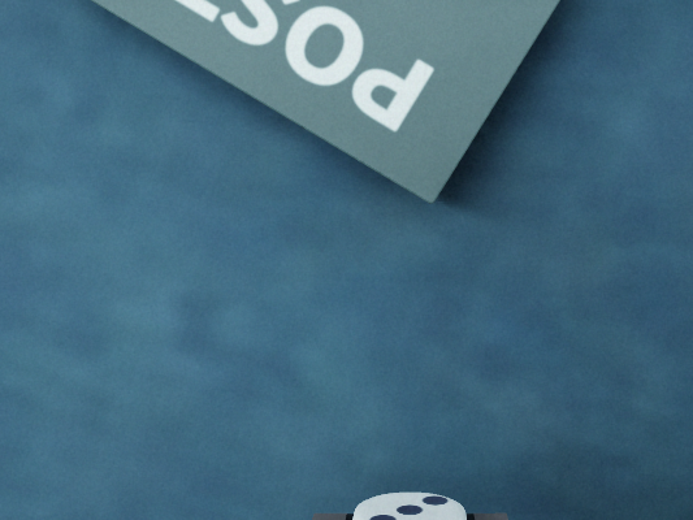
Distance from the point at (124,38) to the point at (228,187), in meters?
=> 0.037
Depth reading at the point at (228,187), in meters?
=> 0.207
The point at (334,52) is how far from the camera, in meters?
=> 0.185
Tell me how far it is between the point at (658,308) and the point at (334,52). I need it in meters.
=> 0.084
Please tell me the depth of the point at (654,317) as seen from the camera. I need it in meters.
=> 0.203
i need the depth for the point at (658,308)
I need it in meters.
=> 0.202
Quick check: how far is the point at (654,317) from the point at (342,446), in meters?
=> 0.070
